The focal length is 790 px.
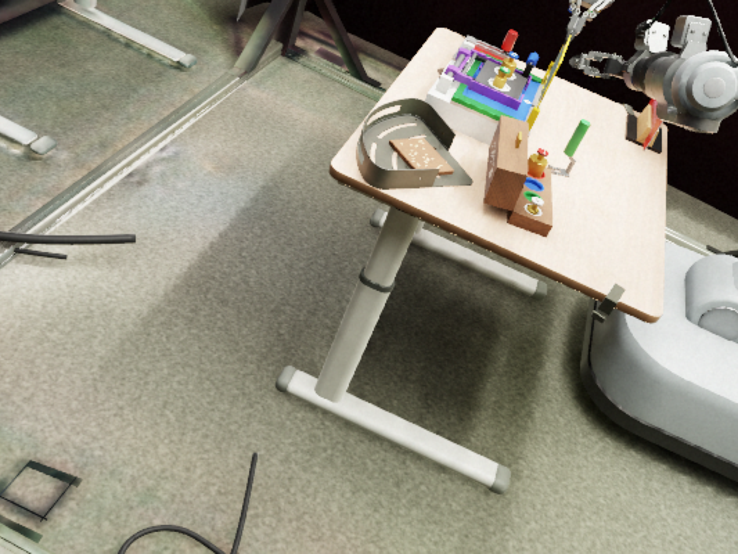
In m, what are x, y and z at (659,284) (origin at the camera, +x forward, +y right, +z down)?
(1.355, 0.494, 0.013)

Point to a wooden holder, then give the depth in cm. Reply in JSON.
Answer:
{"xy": [640, 126], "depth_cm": 179.2}

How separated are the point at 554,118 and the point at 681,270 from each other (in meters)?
0.591

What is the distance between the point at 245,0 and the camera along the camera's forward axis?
9.101 feet

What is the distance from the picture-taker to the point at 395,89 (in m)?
1.602

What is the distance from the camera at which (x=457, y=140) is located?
1.519 metres

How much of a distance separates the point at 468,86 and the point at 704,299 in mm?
764

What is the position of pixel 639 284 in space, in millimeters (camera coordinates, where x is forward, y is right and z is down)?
(1335, 452, 13)

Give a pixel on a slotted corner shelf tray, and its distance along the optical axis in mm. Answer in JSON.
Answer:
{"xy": [388, 179], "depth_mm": 1297}

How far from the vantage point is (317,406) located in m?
1.659

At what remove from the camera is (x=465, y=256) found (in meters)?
2.201

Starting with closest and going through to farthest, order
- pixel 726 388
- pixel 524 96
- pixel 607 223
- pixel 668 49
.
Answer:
pixel 607 223
pixel 524 96
pixel 726 388
pixel 668 49

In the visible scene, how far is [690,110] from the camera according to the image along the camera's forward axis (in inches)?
42.14

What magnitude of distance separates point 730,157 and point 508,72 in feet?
4.704

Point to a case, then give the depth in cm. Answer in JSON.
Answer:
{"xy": [508, 173], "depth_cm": 129.2}

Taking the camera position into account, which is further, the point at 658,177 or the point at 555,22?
the point at 555,22

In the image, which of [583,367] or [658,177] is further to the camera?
[583,367]

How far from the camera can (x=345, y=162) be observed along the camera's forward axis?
1.336m

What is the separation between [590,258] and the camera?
1349 millimetres
